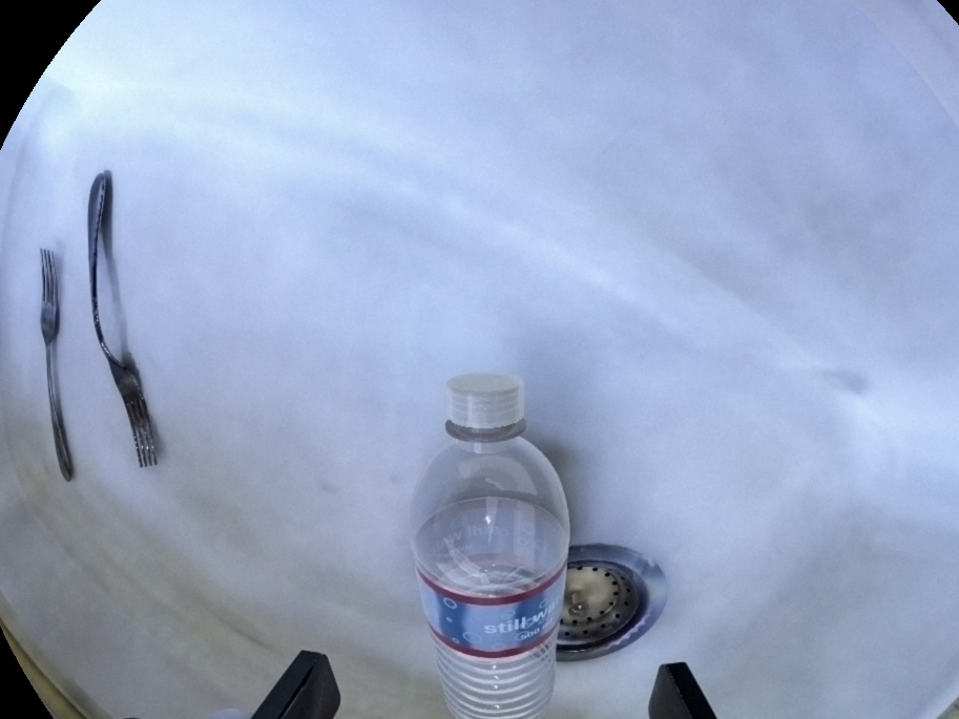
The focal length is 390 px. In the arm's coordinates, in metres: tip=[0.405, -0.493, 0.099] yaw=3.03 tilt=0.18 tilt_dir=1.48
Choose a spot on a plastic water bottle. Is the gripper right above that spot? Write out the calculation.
Plastic water bottle: at (473, 531)
Spot straight below the gripper: (498, 584)
Offset right in the image ≈ -0.007 m
Offset up in the image ≈ 0.021 m
Image right, in the arm's axes = (cos(yaw), sin(yaw)) = (cos(3.03), sin(3.03)) = (-0.994, 0.111)
Image up, in the arm's axes = (-sin(yaw), cos(yaw)) = (-0.111, -0.994)
Move = offset right × image right + offset up × image up = -0.007 × (-0.994, 0.111) + 0.021 × (-0.111, -0.994) = (0.005, -0.022) m
Goal = tip + move = (0.405, -0.493) + (0.005, -0.022) = (0.410, -0.515) m
Distance to move = √(0.005² + (-0.022)²) = 0.023 m
Lined up (within 0.02 m)? 0.023 ≥ 0.02, so no
